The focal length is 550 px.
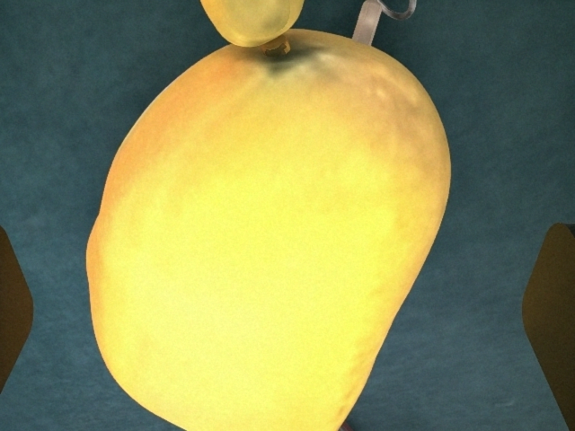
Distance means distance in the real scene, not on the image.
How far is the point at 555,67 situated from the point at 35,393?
323mm

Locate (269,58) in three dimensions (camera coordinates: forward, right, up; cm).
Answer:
(13.7, -0.4, 3.9)

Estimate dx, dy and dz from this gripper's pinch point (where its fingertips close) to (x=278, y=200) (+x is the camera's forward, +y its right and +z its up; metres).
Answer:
(0.037, 0.000, 0.009)

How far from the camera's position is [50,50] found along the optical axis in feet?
0.648

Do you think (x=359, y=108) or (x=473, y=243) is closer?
(x=359, y=108)

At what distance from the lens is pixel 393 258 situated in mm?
144

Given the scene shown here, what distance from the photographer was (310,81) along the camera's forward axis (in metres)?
0.132

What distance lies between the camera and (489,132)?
22.0 cm

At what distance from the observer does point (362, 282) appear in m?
0.143

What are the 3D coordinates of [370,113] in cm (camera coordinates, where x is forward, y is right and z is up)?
(13.3, 2.0, 2.5)

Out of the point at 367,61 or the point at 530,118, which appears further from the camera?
the point at 530,118

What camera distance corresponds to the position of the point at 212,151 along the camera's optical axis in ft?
0.423

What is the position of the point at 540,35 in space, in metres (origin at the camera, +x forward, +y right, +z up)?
(0.196, 0.091, 0.065)

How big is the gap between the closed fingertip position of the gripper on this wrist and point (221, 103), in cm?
5.7

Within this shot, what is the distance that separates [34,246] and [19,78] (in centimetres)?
8.5

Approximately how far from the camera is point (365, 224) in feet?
0.439

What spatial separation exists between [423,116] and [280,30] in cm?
4.9

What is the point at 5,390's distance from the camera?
1.065 feet

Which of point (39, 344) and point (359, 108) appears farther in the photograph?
point (39, 344)

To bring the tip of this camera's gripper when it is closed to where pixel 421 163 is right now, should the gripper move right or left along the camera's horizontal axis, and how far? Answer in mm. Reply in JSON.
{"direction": "right", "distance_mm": 37}

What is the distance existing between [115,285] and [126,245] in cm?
1.9

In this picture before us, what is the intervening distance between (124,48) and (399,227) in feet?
0.401

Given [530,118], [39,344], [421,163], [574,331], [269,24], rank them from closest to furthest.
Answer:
[574,331], [269,24], [421,163], [530,118], [39,344]

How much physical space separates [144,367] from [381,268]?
8.5 cm

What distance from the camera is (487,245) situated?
0.846 ft

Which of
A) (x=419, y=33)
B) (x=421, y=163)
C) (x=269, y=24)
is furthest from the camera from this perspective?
(x=419, y=33)

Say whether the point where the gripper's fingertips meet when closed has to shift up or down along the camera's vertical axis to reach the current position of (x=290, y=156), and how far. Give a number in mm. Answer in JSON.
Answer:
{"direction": "up", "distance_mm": 19}
